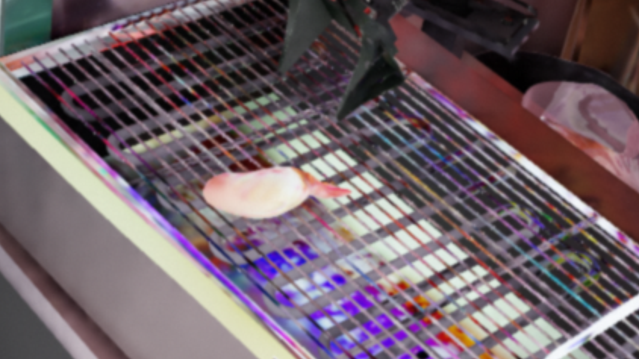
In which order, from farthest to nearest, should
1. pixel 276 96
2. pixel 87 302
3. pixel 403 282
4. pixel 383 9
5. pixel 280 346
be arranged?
pixel 276 96 > pixel 403 282 > pixel 87 302 > pixel 383 9 > pixel 280 346

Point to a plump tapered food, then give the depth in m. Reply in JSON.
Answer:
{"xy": [273, 184], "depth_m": 1.487}

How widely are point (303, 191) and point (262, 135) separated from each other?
130 mm

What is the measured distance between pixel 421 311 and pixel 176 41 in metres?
0.513

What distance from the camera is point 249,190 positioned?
58.33 inches

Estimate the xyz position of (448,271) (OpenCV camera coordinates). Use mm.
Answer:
(132, 94, 1522)

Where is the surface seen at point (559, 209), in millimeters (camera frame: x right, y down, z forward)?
(264, 33, 1643)

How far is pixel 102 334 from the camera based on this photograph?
5.327 ft

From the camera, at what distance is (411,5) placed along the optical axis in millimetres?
2030

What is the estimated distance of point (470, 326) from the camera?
5.552ft

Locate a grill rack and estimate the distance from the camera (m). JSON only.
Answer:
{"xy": [406, 321], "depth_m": 1.438}

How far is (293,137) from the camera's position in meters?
1.651

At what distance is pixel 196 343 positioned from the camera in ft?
4.844

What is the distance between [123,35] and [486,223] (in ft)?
1.572

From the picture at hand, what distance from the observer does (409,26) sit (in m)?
1.838

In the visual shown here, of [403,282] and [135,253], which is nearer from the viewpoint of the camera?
[135,253]

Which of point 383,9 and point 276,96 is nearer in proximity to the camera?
point 383,9

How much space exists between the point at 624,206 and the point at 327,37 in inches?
17.23

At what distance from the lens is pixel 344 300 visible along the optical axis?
1.691 m
